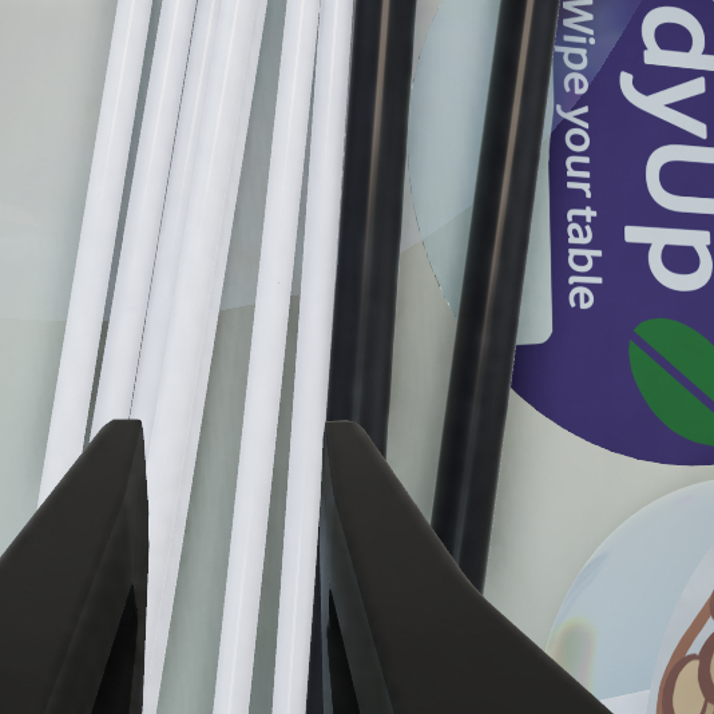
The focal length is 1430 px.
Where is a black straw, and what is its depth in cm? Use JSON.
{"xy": [506, 119], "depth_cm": 26.4}
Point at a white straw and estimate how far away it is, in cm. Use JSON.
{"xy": [149, 165], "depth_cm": 24.7}
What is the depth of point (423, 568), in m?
0.096
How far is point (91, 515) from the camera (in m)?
0.104
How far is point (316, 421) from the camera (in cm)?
25.2
